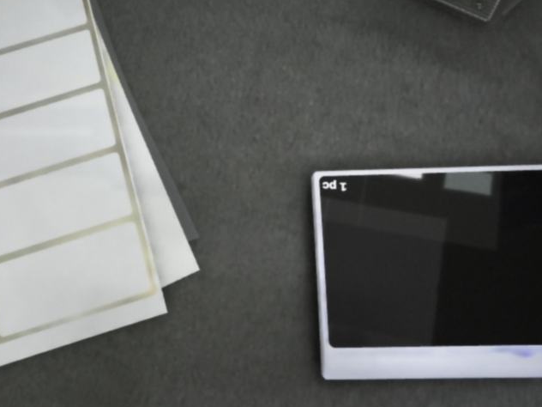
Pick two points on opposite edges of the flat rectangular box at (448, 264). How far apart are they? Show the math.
True size ≈ 12.1 cm
Endpoints: (447, 167), (451, 378)
Size in the image = sqrt((451 - 447)^2 + (378 - 167)^2) = 211 px
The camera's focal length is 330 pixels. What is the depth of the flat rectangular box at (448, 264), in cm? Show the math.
Depth = focal length * true size / size in the image = 330 * 12.1 / 211 = 18.9 cm
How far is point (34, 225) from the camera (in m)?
0.215
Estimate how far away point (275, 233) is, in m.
0.214
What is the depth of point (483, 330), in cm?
18.2
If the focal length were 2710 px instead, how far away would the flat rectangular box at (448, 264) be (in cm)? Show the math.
Depth = focal length * true size / size in the image = 2710 * 12.1 / 211 = 155.4 cm
